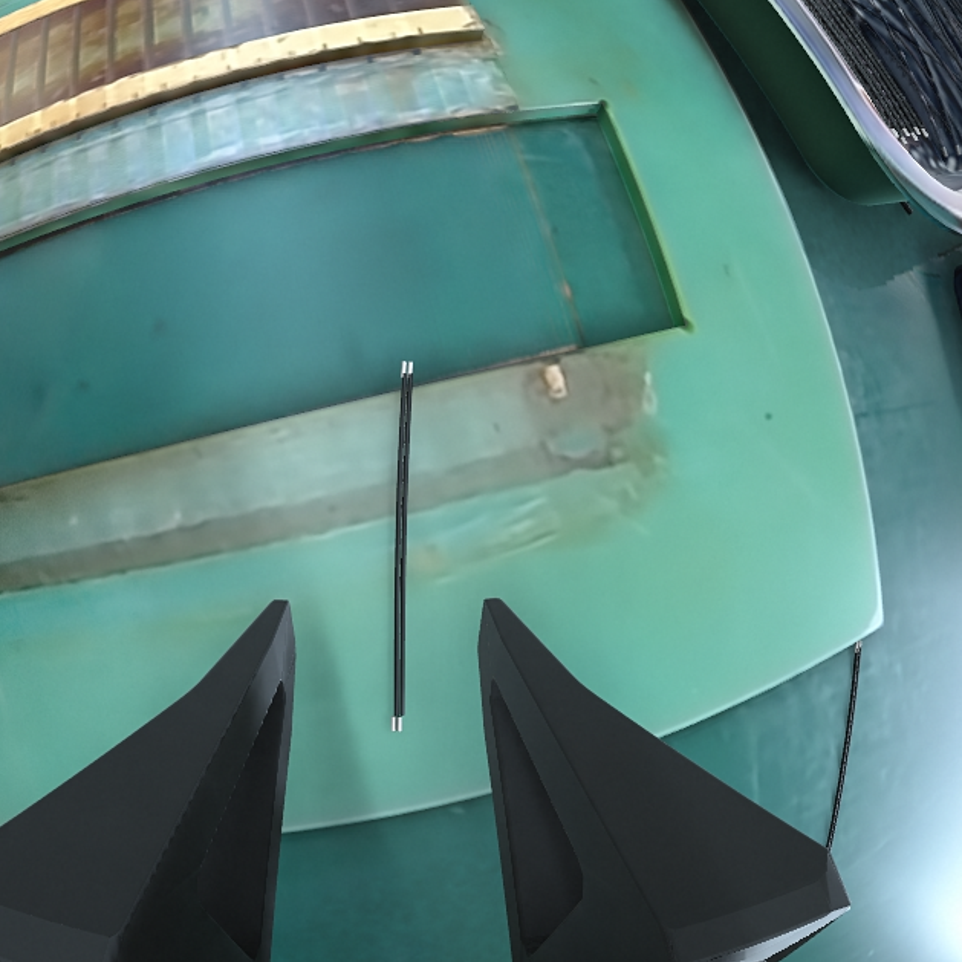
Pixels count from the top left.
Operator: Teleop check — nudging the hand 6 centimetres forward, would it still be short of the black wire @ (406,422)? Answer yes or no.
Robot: No
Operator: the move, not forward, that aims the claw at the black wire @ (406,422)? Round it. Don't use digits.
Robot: Zero centimetres right and two centimetres up
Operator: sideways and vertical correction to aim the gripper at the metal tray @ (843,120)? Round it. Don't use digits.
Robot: Thirteen centimetres right and ten centimetres up
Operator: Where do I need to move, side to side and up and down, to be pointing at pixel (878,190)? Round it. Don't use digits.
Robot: Fifteen centimetres right and eight centimetres up
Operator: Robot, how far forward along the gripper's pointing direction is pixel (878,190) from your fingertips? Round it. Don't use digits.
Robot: Six centimetres
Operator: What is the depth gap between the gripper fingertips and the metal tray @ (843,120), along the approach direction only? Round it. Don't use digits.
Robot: Six centimetres
